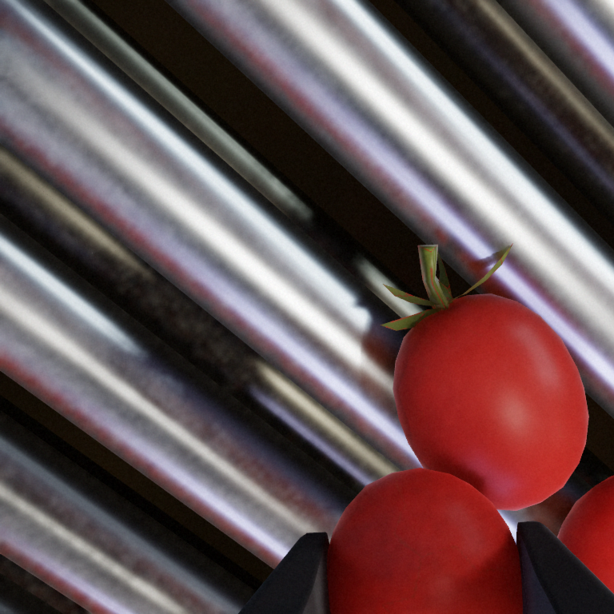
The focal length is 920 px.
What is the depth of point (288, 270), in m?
0.136
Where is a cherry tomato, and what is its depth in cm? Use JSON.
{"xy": [492, 434], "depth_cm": 12.1}
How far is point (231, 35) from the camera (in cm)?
12.0
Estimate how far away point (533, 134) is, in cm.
19.4
